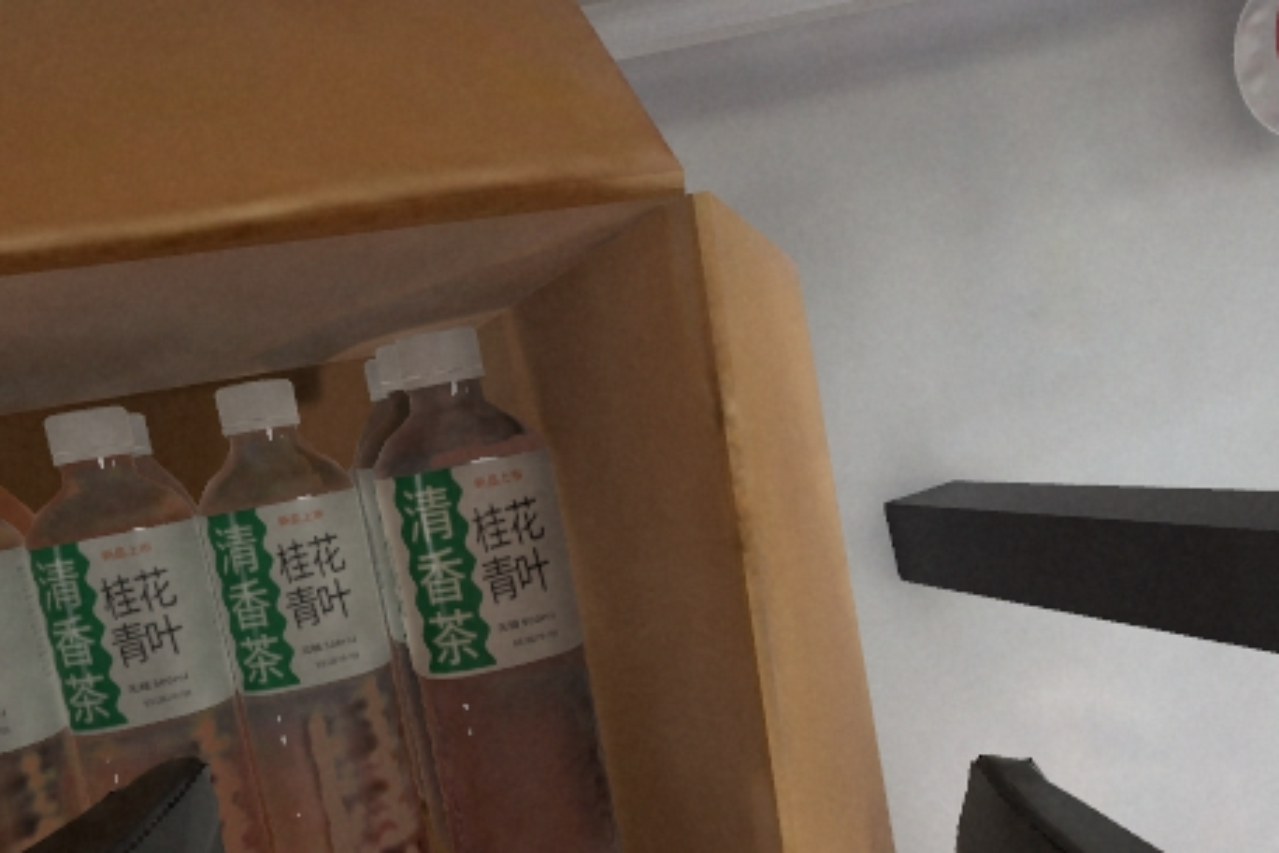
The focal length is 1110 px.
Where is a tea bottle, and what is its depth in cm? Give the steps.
Location: (318, 576)
Opposite edges: (235, 684), (389, 650)
Size in pixels = sqrt((389 - 235)^2 + (684 - 650)^2) = 158 px
True size ≈ 5.8 cm
Distance from the camera = focal length * true size / size in pixels = 1110 * 5.8 / 158 = 40.7 cm
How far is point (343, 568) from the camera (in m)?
0.411
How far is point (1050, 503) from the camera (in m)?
0.492
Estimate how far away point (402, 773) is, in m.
0.429
